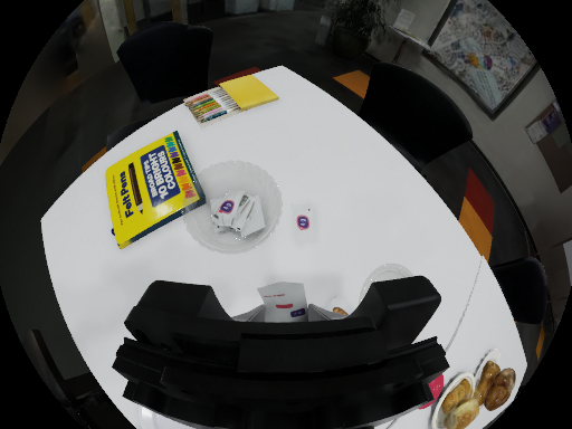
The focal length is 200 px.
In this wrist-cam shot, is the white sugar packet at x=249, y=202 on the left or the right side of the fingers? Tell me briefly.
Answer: Easy: left.
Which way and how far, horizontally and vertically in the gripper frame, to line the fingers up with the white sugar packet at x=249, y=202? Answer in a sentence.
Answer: To line the gripper up with the white sugar packet at x=249, y=202 in its own frame, it should move 0.048 m left and 0.028 m up.
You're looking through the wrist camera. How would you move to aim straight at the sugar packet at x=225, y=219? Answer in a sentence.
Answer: The move is 0.080 m left and 0.012 m up.
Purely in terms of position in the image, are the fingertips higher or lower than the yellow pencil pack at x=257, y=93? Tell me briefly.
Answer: In the image, the fingertips appear lower than the yellow pencil pack at x=257, y=93.
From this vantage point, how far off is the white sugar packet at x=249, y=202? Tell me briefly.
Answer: Depth: 0.279 m.
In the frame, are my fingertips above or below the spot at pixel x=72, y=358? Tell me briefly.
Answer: The fingertips appear above the spot at pixel x=72, y=358 in the frame.
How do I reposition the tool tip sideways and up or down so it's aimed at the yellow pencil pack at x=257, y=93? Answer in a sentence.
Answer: It needs 0.057 m left and 0.210 m up.
